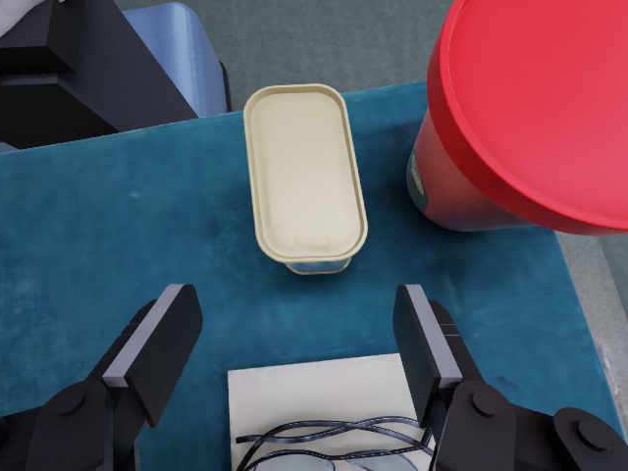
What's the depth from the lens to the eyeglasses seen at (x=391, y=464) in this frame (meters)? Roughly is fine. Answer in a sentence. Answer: The distance from the camera to the eyeglasses seen at (x=391, y=464) comes out to 0.18 metres.
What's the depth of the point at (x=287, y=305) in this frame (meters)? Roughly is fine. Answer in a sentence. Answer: The distance from the camera to the point at (x=287, y=305) comes out to 0.21 metres.
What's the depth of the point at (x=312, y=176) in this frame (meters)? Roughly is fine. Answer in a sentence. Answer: The distance from the camera to the point at (x=312, y=176) comes out to 0.14 metres.
